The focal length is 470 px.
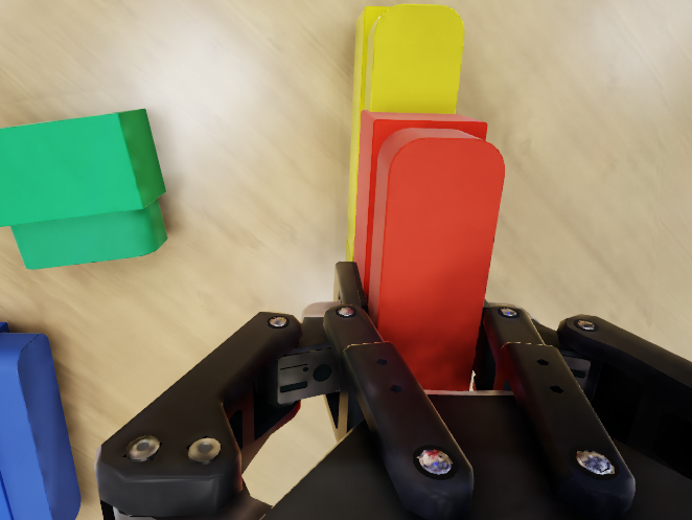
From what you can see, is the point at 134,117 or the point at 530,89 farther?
the point at 530,89

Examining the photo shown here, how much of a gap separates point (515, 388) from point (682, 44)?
194mm

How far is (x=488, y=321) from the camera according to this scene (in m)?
0.126

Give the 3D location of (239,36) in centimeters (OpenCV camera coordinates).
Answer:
(-4.5, -9.4, 19.3)

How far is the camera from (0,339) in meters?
0.222

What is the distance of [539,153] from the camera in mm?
219

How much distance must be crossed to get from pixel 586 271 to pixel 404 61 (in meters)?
0.157

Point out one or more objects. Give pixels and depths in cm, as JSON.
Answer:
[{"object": "green block", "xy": [58, 216], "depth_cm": 18.4}]

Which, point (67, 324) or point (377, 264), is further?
point (67, 324)

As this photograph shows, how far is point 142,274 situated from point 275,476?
14.6cm

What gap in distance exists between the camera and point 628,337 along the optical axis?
0.120 metres

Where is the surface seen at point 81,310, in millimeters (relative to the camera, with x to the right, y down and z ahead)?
(-137, 26, 235)

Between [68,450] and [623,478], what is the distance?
284mm

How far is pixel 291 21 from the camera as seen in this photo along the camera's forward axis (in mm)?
192

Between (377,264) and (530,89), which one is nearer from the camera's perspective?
(377,264)

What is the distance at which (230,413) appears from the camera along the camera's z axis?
95mm

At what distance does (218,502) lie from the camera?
76 millimetres

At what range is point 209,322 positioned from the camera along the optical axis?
24.1 centimetres
